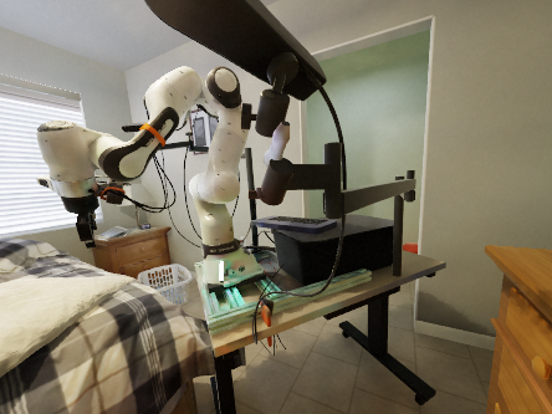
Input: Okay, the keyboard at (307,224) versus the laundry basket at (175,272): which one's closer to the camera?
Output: keyboard
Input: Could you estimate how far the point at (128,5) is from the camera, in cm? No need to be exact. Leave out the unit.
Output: 182
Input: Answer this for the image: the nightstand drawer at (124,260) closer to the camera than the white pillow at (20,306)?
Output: no
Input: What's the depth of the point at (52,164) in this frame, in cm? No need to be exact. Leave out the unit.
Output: 59
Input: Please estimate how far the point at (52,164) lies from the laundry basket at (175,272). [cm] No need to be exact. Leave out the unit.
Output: 216
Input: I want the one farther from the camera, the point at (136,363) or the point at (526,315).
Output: point at (136,363)
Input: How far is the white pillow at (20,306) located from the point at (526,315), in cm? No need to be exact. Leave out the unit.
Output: 145
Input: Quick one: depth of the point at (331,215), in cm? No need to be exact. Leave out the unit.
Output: 21
